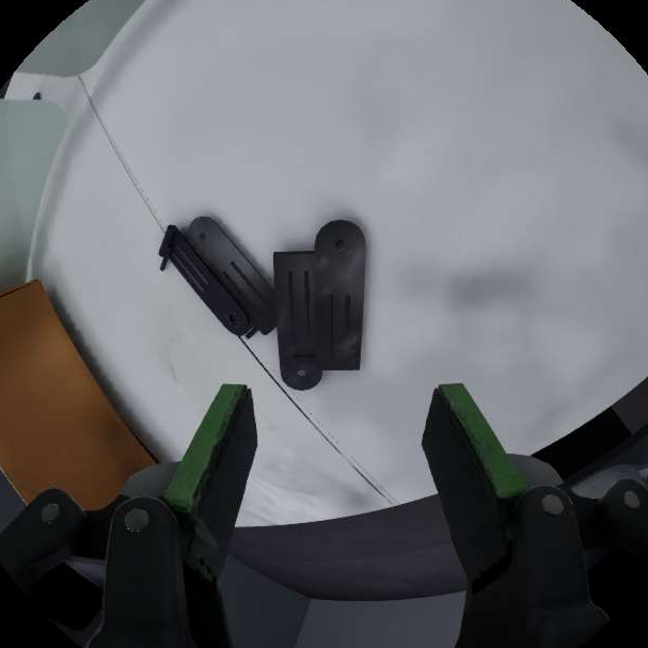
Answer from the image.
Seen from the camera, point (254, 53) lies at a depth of 125 mm.
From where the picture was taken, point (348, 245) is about 156 mm away.
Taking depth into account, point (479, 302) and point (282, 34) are 226 mm apart.
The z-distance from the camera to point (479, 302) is 155 mm.
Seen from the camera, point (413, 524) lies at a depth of 1348 mm.
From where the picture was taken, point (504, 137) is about 114 mm away.
